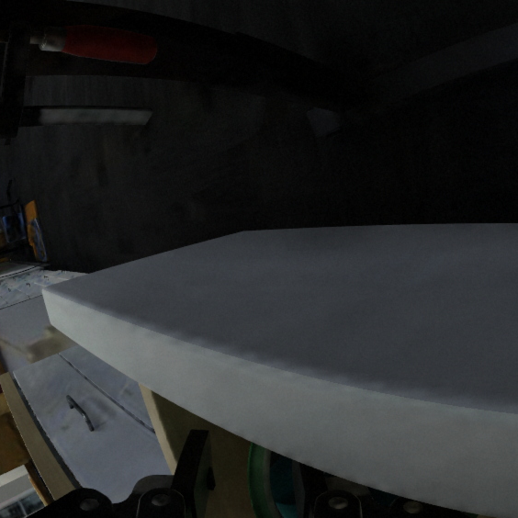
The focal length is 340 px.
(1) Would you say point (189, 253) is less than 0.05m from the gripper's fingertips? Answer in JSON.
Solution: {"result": false}
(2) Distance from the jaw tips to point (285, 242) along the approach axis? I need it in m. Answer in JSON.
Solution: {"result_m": 0.05}
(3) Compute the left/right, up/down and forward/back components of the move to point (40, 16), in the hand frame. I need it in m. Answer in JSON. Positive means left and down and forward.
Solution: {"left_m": 0.19, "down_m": -0.28, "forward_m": 0.10}
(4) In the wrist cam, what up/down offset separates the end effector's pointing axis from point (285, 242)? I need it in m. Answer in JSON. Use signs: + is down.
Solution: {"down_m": -0.08}
